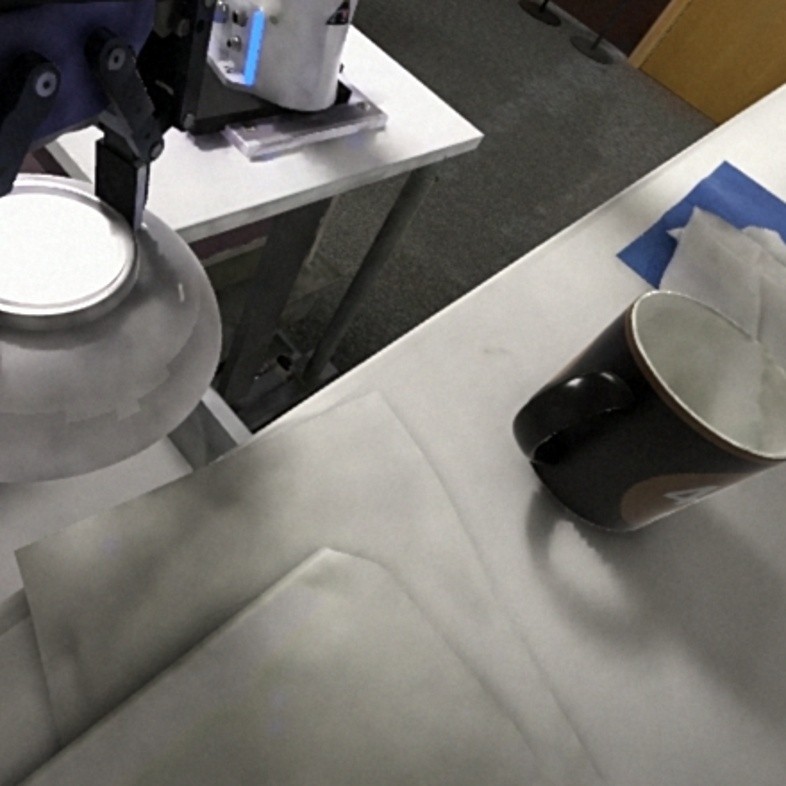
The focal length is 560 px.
The scene depth at the black mug is two hundred sixty-one millimetres.
The longest side of the black mug is approximately one hundred twenty-four millimetres.
